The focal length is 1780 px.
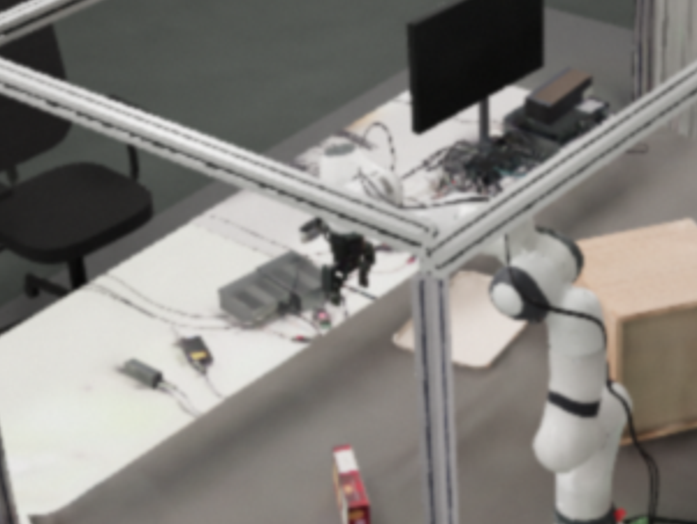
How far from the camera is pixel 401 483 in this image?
3.911 meters

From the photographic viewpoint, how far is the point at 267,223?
4.954m

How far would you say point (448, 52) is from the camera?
15.801 feet

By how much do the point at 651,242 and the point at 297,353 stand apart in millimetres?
917

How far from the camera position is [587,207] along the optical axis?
4889mm

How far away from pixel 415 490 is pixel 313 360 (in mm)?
569

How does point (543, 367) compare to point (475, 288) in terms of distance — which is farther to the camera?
point (475, 288)

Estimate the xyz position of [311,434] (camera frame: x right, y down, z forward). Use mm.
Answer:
(-85, 397, 4083)

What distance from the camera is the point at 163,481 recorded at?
13.035 feet

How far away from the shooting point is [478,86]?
16.290 feet

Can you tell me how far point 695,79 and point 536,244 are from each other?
1.821 feet

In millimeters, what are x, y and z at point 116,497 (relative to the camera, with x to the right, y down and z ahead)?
(-513, 520, 3935)

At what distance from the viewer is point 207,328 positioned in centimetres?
448.3

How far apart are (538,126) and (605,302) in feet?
4.818

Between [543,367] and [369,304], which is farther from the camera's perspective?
[369,304]

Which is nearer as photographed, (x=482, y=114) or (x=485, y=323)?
(x=485, y=323)

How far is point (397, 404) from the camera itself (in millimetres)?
4160
